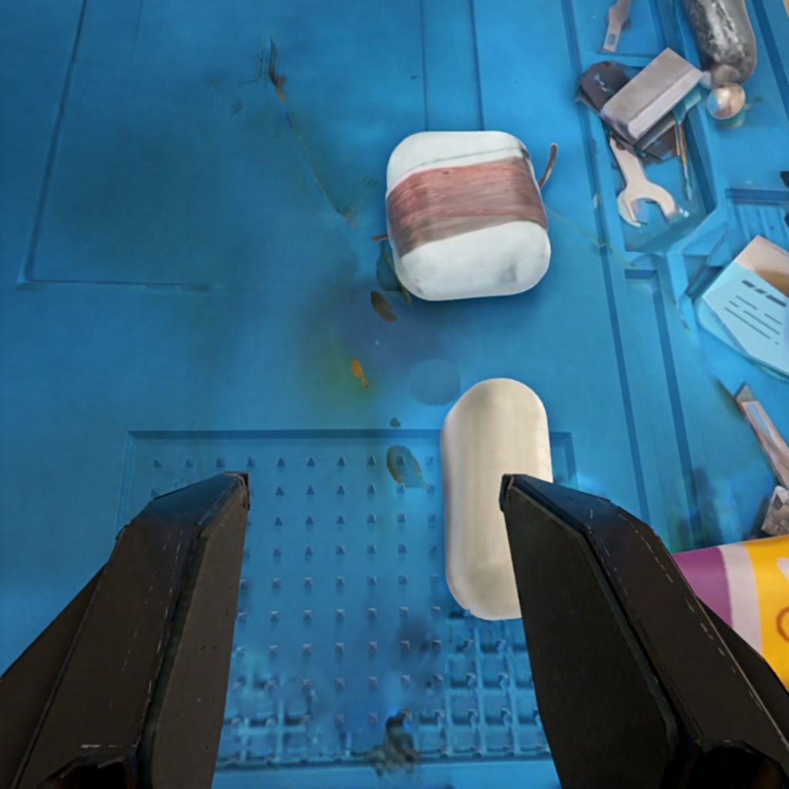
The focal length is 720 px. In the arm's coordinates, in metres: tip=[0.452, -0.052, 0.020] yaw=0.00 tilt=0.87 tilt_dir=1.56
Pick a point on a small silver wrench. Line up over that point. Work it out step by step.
Small silver wrench: pixel (624, 153)
Spot straight below the gripper: (354, 576)
Error right in the image ≈ 0.090 m
Error up in the image ≈ 0.137 m
Image right, in the arm's axes = (cos(yaw), sin(yaw)) = (cos(0.00), sin(0.00)) = (1.000, 0.000)
Image up, in the arm's axes = (-sin(yaw), cos(yaw)) = (0.000, 1.000)
Move = error right × image right + error up × image up = 0.090 × (1.000, 0.000) + 0.137 × (0.000, 1.000) = (0.090, 0.137) m
Goal = tip + move = (0.452, -0.052) + (0.090, 0.137) = (0.542, 0.085) m
Length of the move = √(0.090² + 0.137²) = 0.164 m
Lined up before moving (within 0.02 m)? 0.164 ≥ 0.02, so no
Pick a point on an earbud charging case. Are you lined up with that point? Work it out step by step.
Earbud charging case: pixel (444, 192)
Spot straight below the gripper: (354, 576)
Error right in the image ≈ 0.024 m
Error up in the image ≈ 0.101 m
Image right, in the arm's axes = (cos(yaw), sin(yaw)) = (cos(0.00), sin(0.00)) = (1.000, 0.000)
Image up, in the arm's axes = (-sin(yaw), cos(yaw)) = (0.000, 1.000)
Move = error right × image right + error up × image up = 0.024 × (1.000, 0.000) + 0.101 × (0.000, 1.000) = (0.024, 0.101) m
Goal = tip + move = (0.452, -0.052) + (0.024, 0.101) = (0.476, 0.049) m
Length of the move = √(0.024² + 0.101²) = 0.104 m
Lined up (within 0.02 m)? 0.104 ≥ 0.02, so no
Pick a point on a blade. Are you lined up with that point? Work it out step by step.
Blade: pixel (618, 15)
Spot straight below the gripper: (354, 576)
Error right in the image ≈ 0.097 m
Error up in the image ≈ 0.201 m
Image right, in the arm's axes = (cos(yaw), sin(yaw)) = (cos(0.00), sin(0.00)) = (1.000, 0.000)
Image up, in the arm's axes = (-sin(yaw), cos(yaw)) = (0.000, 1.000)
Move = error right × image right + error up × image up = 0.097 × (1.000, 0.000) + 0.201 × (0.000, 1.000) = (0.097, 0.201) m
Goal = tip + move = (0.452, -0.052) + (0.097, 0.201) = (0.549, 0.149) m
Length of the move = √(0.097² + 0.201²) = 0.223 m
Lined up (within 0.02 m)? 0.223 ≥ 0.02, so no
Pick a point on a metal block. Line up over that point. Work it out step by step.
Metal block: pixel (634, 105)
Spot straight below the gripper: (354, 576)
Error right in the image ≈ 0.092 m
Error up in the image ≈ 0.150 m
Image right, in the arm's axes = (cos(yaw), sin(yaw)) = (cos(0.00), sin(0.00)) = (1.000, 0.000)
Image up, in the arm's axes = (-sin(yaw), cos(yaw)) = (0.000, 1.000)
Move = error right × image right + error up × image up = 0.092 × (1.000, 0.000) + 0.150 × (0.000, 1.000) = (0.092, 0.150) m
Goal = tip + move = (0.452, -0.052) + (0.092, 0.150) = (0.544, 0.098) m
Length of the move = √(0.092² + 0.150²) = 0.176 m
Lined up before moving (within 0.02 m)? 0.176 ≥ 0.02, so no
